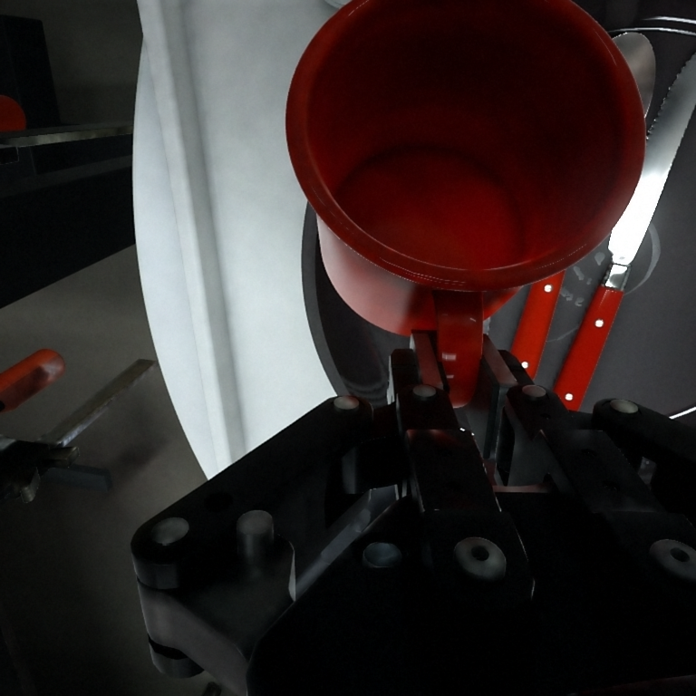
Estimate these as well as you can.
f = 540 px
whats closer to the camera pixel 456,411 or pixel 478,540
pixel 478,540
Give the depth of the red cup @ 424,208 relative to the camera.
0.215 meters
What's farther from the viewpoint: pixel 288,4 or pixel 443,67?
pixel 288,4
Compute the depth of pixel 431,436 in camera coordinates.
0.100 meters
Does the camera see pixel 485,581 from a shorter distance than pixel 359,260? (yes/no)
yes
